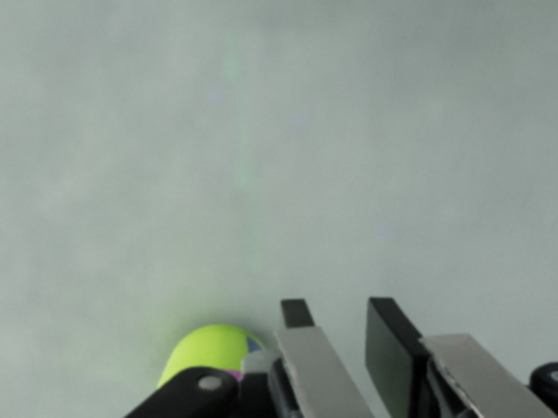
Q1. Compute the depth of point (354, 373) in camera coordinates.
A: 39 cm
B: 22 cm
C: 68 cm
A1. B

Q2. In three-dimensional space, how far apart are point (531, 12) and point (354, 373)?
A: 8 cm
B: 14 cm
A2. B

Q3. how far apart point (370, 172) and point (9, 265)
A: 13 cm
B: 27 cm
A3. A

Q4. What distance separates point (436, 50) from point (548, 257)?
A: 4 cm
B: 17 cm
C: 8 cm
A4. C

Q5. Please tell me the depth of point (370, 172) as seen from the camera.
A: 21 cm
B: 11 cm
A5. A

